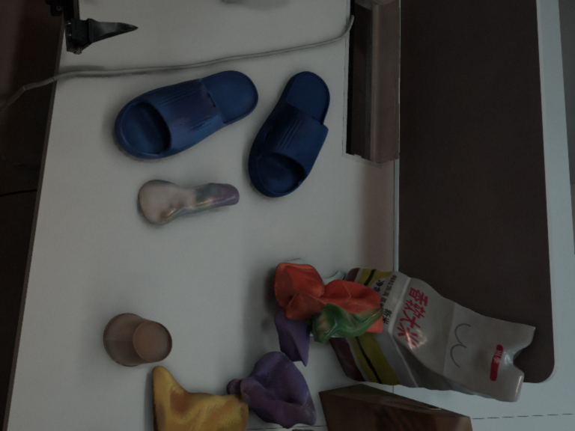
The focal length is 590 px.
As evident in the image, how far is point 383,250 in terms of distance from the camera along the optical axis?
1.184m

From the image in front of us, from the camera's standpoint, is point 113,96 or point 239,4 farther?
point 239,4

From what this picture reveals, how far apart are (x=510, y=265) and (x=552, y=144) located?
32.51 inches

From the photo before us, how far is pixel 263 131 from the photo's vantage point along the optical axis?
1019 millimetres

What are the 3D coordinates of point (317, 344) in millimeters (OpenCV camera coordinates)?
(53, 230, 1047)

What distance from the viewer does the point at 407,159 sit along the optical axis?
1207 mm

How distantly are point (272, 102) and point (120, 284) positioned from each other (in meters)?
0.435

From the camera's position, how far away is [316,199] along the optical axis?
1098mm

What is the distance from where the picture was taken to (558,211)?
1.617 metres

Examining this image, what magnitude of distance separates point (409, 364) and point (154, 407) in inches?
16.36

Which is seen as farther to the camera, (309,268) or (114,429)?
(309,268)

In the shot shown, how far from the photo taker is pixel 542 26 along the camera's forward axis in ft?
5.649

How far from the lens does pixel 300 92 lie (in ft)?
3.582

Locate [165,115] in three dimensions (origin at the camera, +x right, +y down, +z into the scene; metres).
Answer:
(-0.179, -0.147, 0.862)

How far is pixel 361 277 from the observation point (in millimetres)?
1052

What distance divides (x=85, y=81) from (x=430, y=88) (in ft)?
2.211
